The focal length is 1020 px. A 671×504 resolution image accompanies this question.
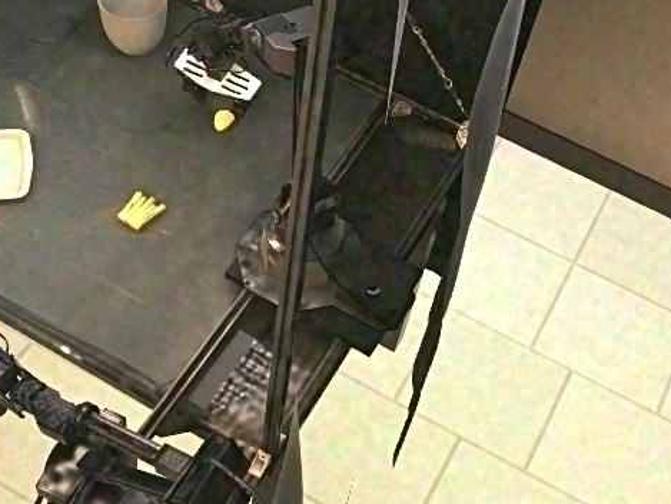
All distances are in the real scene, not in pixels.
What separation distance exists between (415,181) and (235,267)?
388mm

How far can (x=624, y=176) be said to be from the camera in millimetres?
2810

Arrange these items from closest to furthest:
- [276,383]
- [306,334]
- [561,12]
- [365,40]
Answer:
[276,383] → [306,334] → [365,40] → [561,12]

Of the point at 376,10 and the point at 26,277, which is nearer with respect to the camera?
the point at 26,277

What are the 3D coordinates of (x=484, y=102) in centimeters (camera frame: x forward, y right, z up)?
(145.3, 21.4, 21.5)

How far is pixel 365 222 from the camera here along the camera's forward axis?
1.76 m

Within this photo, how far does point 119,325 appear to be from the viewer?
1597 mm

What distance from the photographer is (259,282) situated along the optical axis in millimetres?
1626

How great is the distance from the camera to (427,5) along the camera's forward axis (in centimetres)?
175.1

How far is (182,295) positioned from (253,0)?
64.5cm

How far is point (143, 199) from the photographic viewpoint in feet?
5.66

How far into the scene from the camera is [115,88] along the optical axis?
1875 mm

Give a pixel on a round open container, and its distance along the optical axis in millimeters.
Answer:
(132, 16), 1953 millimeters

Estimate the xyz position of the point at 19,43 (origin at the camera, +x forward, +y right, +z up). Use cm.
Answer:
(191.2, -58.6, 38.6)

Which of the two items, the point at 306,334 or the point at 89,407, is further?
the point at 306,334

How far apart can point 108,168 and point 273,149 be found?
29.2 cm

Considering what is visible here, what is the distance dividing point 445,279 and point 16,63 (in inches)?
34.69

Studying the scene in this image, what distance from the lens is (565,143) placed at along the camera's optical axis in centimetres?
283.3
